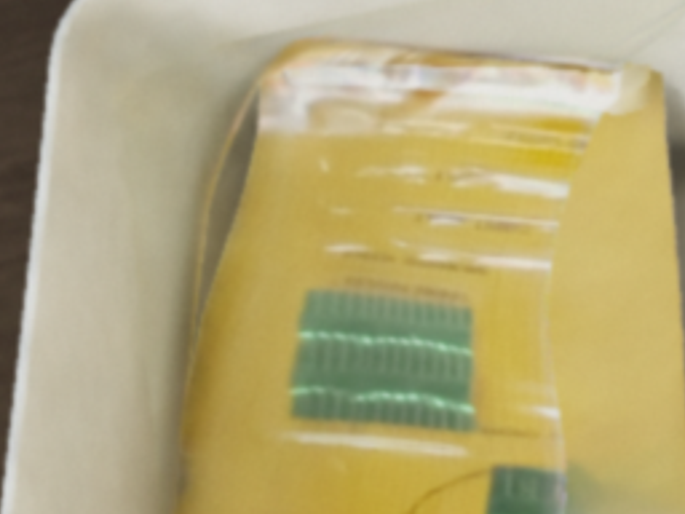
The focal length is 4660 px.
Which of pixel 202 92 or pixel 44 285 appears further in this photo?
pixel 202 92

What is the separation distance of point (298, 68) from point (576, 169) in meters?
0.062

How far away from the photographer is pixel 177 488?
37.30 inches

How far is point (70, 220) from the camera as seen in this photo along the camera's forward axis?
92.6cm

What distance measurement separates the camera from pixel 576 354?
955mm

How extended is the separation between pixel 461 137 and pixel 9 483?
14.3cm

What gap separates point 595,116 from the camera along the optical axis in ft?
3.183

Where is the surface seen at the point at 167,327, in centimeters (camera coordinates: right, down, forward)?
(-3.6, 1.5, 95.8)

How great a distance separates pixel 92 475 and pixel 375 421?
2.57 inches

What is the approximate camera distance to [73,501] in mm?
904

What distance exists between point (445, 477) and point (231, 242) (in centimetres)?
7.6

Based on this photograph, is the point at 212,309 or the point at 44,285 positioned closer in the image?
the point at 44,285

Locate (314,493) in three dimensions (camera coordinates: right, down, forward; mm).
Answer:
(-6, 48, 938)

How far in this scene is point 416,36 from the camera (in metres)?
0.968

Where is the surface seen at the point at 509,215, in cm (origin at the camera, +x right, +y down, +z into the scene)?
(3.5, -0.9, 97.2)

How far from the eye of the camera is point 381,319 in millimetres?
959

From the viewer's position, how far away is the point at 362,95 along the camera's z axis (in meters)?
0.978

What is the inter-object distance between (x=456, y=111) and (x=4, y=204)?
0.120 meters

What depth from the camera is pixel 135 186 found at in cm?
95.7
